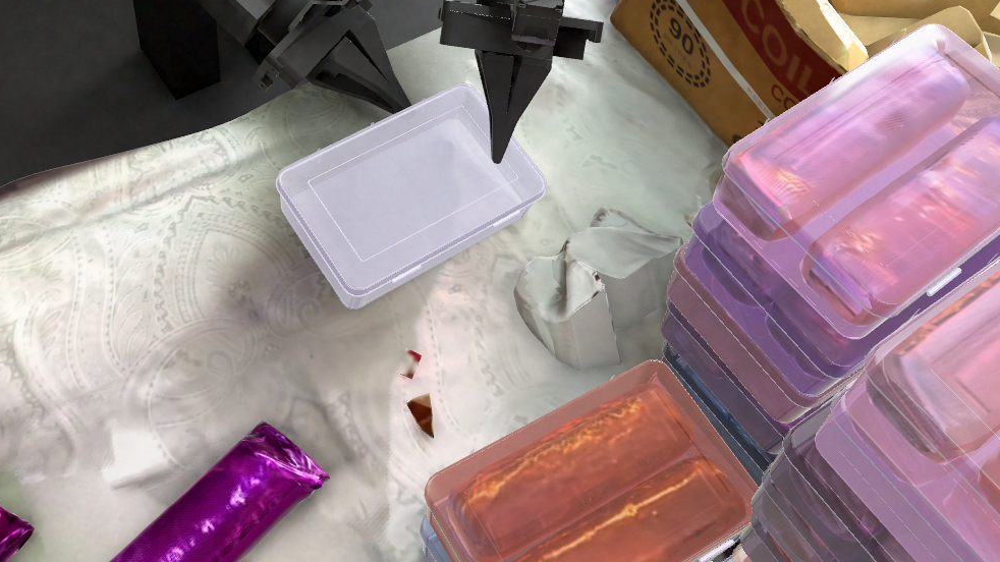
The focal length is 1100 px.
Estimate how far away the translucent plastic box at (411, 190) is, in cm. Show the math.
Physical size ≈ 10.4 cm
Opposite edges: (373, 122), (449, 258)
Size in pixels = sqrt((449 - 373)^2 + (258 - 122)^2) = 156 px
Distance = focal length * physical size / size in pixels = 1100 * 10.4 / 156 = 73.3 cm
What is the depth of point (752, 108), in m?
0.74
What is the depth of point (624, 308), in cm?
71.4
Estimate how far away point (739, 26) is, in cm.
70.9
